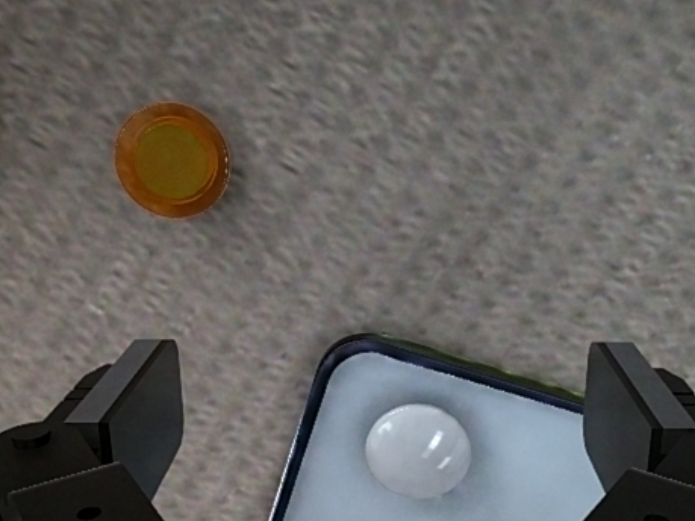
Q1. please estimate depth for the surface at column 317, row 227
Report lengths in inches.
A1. Around 8.6 in.

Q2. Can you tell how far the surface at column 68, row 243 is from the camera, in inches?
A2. Estimated at 8.9 in.

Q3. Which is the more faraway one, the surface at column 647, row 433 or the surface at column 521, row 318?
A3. The surface at column 521, row 318, it's more distant.

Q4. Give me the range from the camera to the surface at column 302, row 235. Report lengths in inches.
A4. I'd say 8.6 in.

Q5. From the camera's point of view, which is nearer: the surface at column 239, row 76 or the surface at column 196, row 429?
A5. That's the surface at column 239, row 76.

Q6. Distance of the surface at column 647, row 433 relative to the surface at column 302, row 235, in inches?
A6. Close to 4.8 in.

